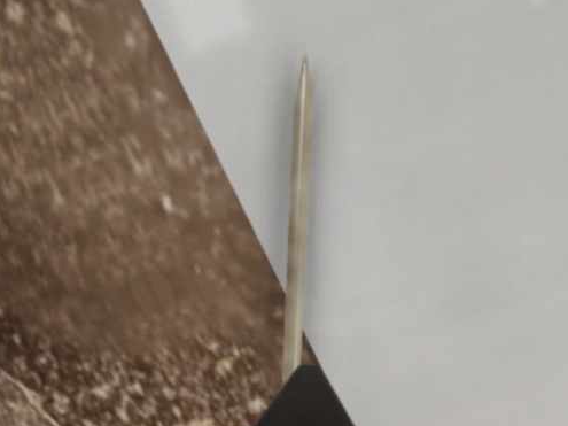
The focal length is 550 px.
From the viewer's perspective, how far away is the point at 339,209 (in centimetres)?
14.0

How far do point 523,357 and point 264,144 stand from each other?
3.53 inches

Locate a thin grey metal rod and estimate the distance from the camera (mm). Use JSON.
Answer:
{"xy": [289, 347], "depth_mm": 139}

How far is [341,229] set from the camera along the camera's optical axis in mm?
141

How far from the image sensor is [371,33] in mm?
129

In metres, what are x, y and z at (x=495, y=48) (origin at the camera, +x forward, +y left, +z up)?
(0.128, -0.049, 0.038)

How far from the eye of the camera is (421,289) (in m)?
0.14

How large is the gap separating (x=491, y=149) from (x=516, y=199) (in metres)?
0.01

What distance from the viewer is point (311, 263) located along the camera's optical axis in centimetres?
14.3

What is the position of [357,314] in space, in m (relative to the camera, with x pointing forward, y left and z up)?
(0.146, -0.020, -0.027)

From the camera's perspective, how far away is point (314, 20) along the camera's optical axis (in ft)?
0.42

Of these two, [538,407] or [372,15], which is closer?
[372,15]

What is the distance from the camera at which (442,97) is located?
0.431ft

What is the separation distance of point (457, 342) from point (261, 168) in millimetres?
70

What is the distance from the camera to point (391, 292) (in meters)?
0.14

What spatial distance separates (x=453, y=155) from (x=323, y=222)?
0.04 metres
